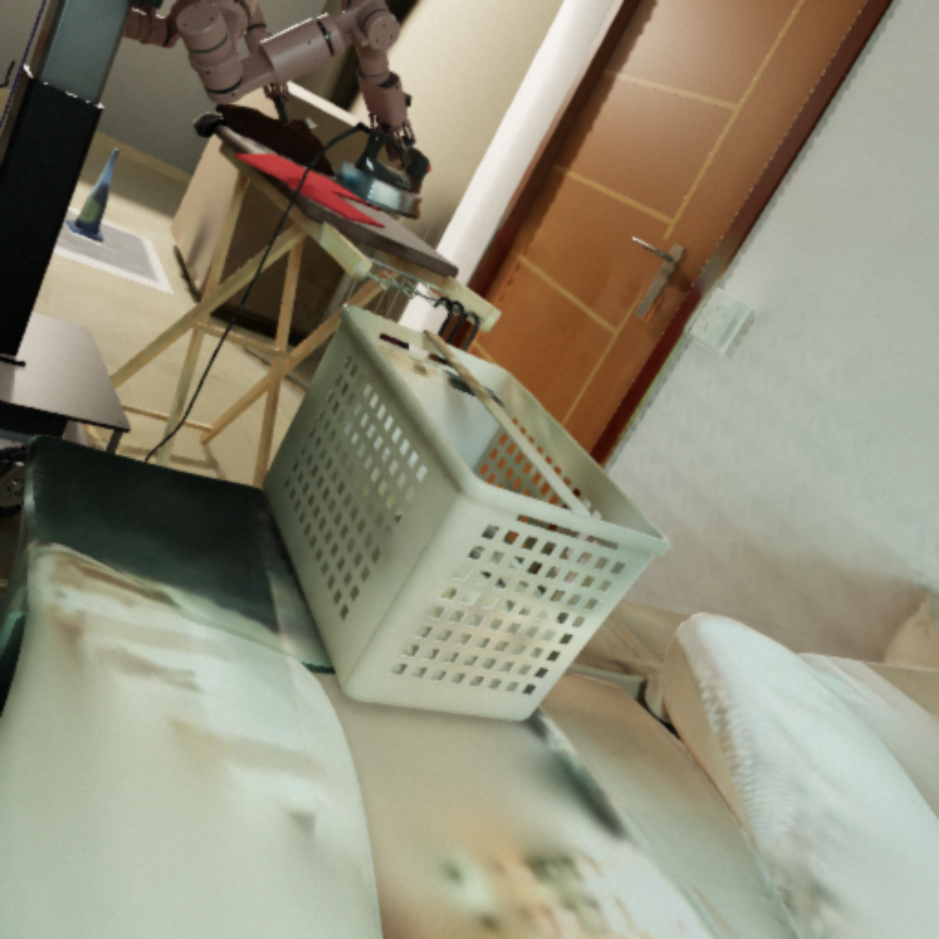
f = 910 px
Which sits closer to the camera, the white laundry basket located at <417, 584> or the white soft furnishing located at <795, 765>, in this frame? white laundry basket
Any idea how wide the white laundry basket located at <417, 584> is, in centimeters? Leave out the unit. 47.0
